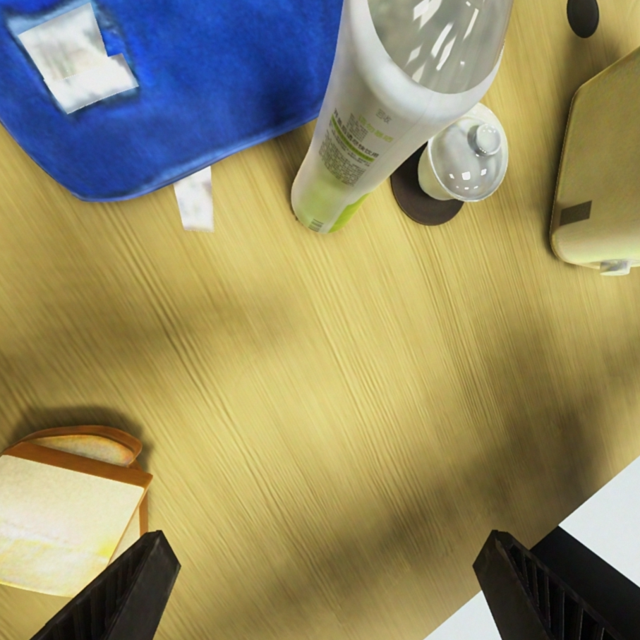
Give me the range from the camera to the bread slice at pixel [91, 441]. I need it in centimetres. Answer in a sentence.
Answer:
The bread slice at pixel [91, 441] sits about 19.6 centimeters away.
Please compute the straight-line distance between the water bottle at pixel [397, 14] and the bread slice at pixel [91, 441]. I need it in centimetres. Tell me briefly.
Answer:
~30.1 centimeters
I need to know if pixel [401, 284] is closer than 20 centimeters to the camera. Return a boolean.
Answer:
False
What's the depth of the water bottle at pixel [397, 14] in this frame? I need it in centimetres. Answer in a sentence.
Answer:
It's about 7.3 centimeters away.
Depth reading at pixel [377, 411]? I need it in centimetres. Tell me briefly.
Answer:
Approximately 28.4 centimeters.
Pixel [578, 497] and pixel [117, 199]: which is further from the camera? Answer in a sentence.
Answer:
It's pixel [578, 497].
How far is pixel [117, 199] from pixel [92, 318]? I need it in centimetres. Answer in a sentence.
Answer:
I'd say 10.3 centimeters.
